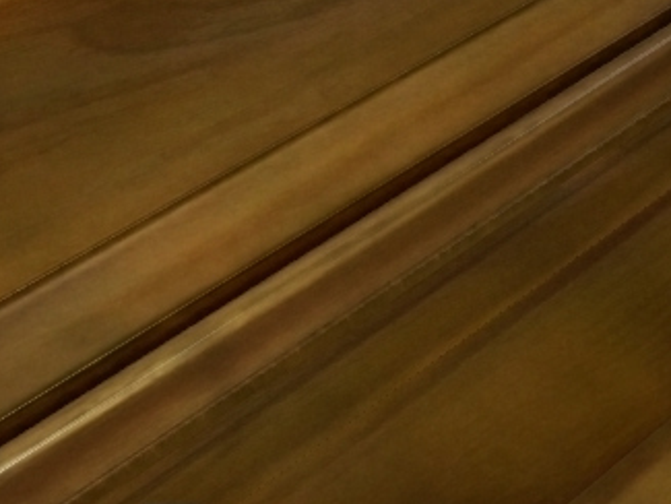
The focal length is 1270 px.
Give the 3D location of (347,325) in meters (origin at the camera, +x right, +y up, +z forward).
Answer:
(0.003, -0.018, 0.305)

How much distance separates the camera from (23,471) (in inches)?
9.85

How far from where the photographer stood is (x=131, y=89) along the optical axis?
1.149ft

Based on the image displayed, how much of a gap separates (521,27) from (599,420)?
152 mm

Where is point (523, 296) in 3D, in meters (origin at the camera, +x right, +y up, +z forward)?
(0.042, -0.010, 0.286)

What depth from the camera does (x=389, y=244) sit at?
0.993ft

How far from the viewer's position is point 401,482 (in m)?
0.248

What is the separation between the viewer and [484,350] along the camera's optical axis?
0.274 m

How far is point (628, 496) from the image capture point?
243 mm

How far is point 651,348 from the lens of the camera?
273 millimetres

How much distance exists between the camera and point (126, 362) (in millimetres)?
290

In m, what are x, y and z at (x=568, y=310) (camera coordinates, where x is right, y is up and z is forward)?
(0.052, -0.013, 0.282)

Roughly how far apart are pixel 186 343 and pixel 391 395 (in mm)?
45

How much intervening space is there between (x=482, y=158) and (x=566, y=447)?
8.9 cm

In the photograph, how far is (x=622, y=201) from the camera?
315 mm

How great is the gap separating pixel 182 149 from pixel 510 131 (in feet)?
0.276

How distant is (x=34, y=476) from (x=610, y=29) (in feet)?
0.715
